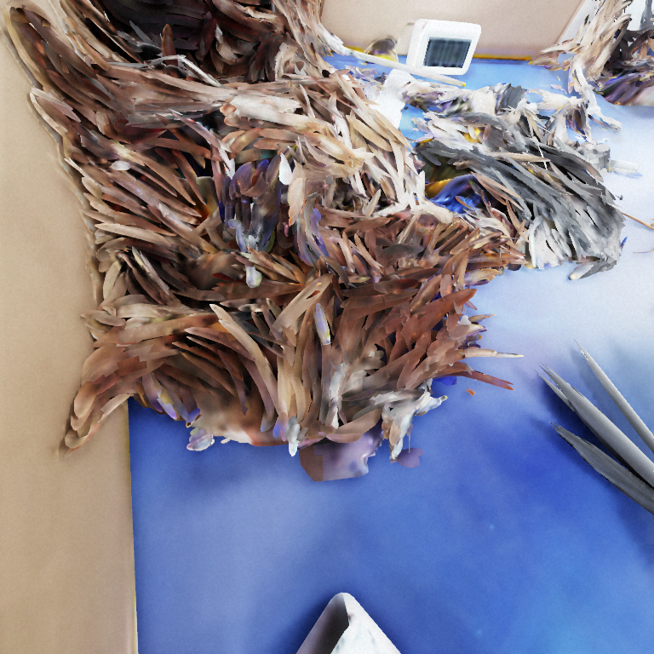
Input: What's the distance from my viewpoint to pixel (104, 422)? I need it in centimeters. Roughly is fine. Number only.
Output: 13
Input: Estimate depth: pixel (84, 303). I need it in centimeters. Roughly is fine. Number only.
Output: 14
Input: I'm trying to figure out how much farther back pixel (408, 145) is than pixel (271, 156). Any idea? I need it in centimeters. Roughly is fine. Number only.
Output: 4
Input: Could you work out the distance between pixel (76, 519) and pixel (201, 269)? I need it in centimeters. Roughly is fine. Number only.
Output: 13
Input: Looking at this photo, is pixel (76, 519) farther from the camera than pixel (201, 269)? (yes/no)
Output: No
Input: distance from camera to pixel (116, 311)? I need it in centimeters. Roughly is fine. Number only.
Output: 14
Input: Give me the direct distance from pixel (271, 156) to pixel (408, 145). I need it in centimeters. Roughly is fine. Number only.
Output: 12
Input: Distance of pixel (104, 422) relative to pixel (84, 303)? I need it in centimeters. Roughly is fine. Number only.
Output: 7
